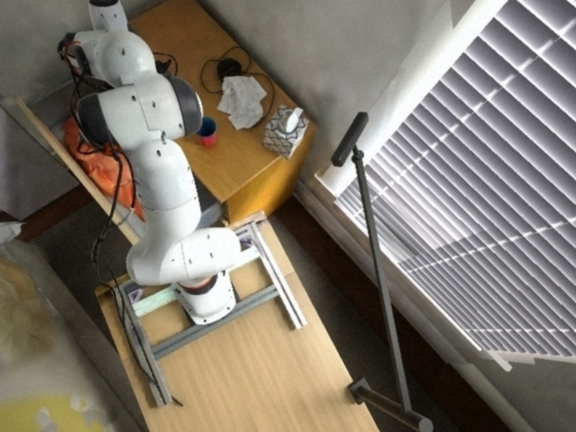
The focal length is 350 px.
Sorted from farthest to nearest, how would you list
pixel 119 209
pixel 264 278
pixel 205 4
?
1. pixel 205 4
2. pixel 119 209
3. pixel 264 278

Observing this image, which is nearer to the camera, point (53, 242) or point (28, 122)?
point (28, 122)

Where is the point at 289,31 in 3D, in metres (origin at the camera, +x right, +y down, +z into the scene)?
(0.005, -0.628, 1.194)

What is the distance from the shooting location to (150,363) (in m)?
1.032

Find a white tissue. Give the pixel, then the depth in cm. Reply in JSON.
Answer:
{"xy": [234, 92], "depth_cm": 130.7}

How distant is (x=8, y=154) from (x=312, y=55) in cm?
132.1

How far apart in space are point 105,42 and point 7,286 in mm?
1042

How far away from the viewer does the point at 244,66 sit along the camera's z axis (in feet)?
4.566

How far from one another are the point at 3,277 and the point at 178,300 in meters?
0.657

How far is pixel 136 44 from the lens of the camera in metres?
0.623

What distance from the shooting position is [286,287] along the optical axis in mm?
1156

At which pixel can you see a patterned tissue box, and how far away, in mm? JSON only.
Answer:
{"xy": [283, 130], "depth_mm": 1200}

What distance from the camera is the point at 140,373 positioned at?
3.468ft

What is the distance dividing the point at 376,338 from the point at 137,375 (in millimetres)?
1273

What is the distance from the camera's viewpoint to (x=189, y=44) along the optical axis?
1.382m

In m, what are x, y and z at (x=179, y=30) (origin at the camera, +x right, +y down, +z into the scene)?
(-0.434, -0.738, 1.392)

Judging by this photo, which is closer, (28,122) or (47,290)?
(47,290)

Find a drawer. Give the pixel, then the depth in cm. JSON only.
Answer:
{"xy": [55, 115], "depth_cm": 140.7}

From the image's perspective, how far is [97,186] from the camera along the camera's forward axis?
1.387m

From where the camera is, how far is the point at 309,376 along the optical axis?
3.687 feet
